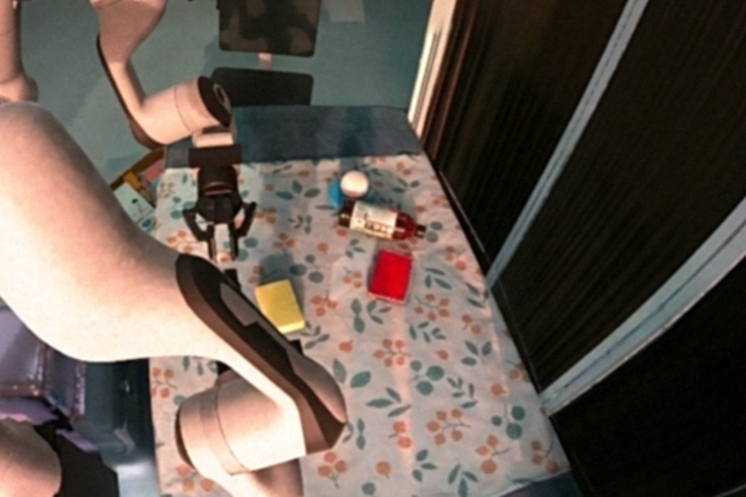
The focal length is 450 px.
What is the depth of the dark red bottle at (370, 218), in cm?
97.9
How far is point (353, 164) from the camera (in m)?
1.161
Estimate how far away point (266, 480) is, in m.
0.423
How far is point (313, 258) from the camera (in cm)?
94.1
